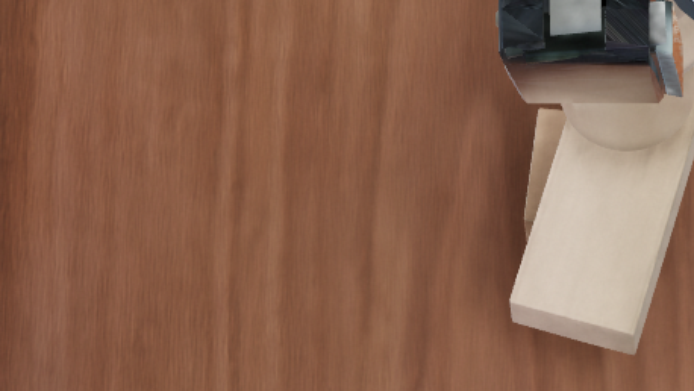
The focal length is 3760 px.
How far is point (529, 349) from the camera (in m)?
0.884
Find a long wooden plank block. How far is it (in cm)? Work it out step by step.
Pixel: (575, 284)
Endpoints: (553, 161), (681, 200)
Apparent size = √((681 - 553)² + (200 - 161)²) = 134 px
Physical size ≈ 3.1 cm
Depth = focal length · physical size / apparent size = 3760 · 3.1 / 134 = 87.0 cm
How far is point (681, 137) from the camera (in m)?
0.857
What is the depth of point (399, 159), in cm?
90.5
